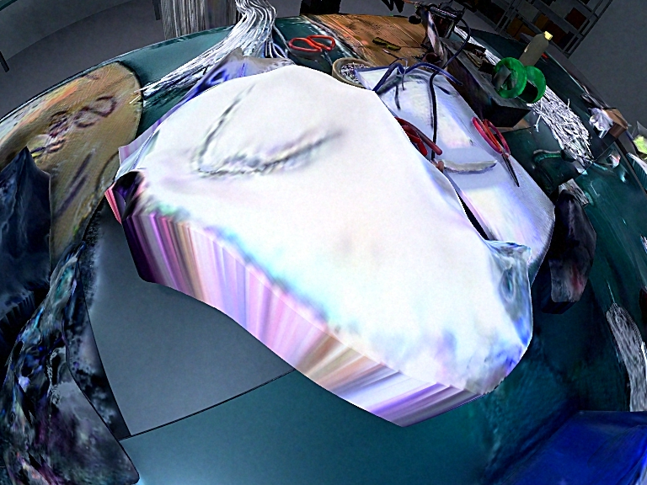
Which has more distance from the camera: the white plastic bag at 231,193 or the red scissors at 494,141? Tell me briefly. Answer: The red scissors, I'd say.
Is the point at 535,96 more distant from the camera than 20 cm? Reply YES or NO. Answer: YES.
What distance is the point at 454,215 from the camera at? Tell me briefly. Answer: Maybe 20.2 cm.
